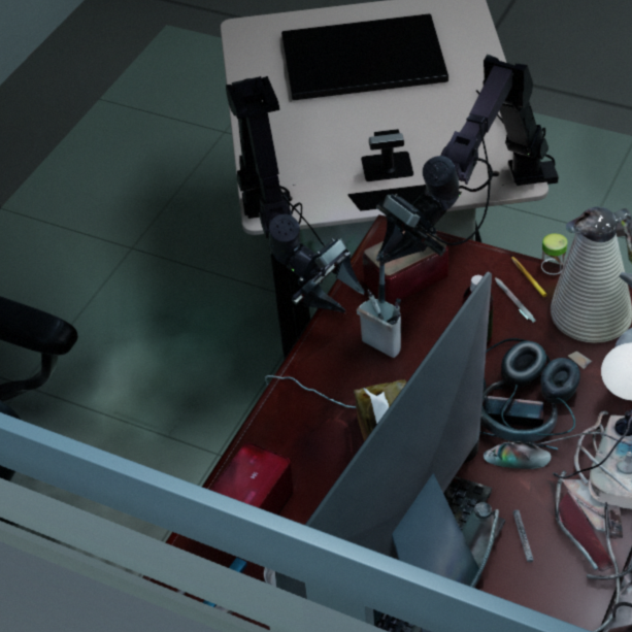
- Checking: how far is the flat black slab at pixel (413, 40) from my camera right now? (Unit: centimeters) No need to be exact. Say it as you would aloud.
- Three hundred fifty-one centimetres
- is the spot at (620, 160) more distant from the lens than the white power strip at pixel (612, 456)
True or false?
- True
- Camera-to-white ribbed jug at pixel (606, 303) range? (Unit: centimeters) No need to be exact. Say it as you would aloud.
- Two hundred seventy-six centimetres
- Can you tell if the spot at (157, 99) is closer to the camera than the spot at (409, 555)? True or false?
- False
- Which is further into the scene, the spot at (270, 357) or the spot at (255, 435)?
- The spot at (270, 357)
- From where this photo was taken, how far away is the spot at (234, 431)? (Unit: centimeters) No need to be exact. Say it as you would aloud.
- Three hundred sixty-one centimetres
